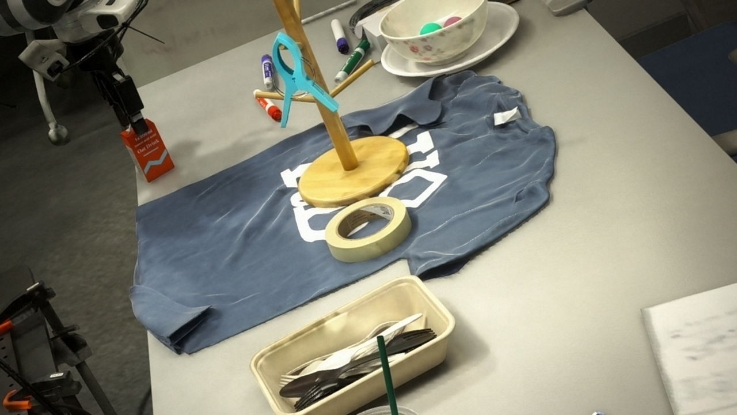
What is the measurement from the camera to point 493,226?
1.692 m

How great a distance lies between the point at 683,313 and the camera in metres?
1.441

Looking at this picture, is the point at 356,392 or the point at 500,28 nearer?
the point at 356,392

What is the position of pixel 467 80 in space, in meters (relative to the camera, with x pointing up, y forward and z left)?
(0.190, 2.051, -0.148)

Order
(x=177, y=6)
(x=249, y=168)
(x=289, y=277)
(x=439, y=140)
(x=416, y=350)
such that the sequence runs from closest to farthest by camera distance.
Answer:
(x=416, y=350)
(x=289, y=277)
(x=439, y=140)
(x=249, y=168)
(x=177, y=6)

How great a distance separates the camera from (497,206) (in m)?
1.740

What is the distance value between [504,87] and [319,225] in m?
0.364

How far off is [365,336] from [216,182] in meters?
0.565

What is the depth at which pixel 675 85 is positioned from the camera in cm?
244.2

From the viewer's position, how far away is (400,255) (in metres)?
1.732

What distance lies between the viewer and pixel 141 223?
2.052 meters

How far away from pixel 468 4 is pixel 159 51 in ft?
3.547

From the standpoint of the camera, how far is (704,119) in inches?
91.12

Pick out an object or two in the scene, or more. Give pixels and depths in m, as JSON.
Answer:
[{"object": "light blue clothespin", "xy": [295, 78], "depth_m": 1.770}, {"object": "red drink carton", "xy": [149, 167], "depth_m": 2.165}, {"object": "white plastic spoon", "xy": [349, 353], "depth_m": 1.562}, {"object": "wooden stand", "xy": [352, 167], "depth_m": 1.939}, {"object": "black cutlery", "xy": [330, 383], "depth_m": 1.502}]

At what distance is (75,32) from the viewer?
2020 mm

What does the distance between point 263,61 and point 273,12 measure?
0.740 m

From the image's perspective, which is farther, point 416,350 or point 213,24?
point 213,24

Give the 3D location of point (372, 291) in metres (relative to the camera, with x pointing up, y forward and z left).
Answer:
(-0.098, 1.603, -0.004)
